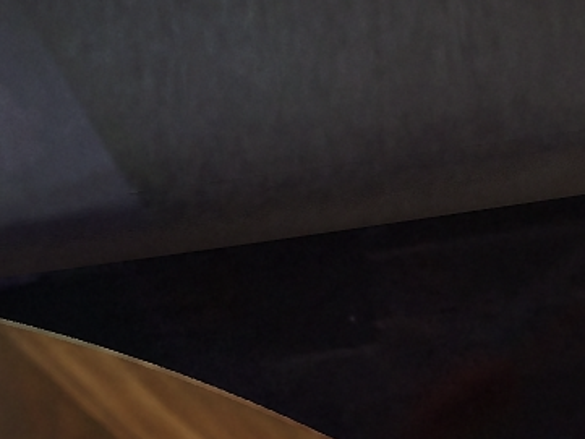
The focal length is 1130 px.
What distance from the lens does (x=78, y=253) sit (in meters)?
1.10

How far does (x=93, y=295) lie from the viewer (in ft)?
4.27

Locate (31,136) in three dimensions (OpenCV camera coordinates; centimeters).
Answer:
(-22.1, -7.0, 95.8)

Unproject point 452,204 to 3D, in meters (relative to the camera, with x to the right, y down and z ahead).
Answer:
(0.161, -0.015, 1.130)

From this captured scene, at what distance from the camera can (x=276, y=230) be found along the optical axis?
1.12 metres

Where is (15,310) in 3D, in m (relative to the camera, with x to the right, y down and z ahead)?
(-0.318, 0.104, 1.304)

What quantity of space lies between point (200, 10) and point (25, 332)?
0.74 metres

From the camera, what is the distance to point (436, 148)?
96.0cm

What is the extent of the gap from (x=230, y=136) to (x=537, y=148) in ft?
0.87

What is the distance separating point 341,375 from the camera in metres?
1.27

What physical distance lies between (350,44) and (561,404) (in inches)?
20.68

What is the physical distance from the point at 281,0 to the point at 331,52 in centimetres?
6.2

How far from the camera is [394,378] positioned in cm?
126.8

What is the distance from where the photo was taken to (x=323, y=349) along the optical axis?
127.8 centimetres

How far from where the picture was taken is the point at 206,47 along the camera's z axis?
957mm

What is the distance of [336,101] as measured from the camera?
3.132 feet
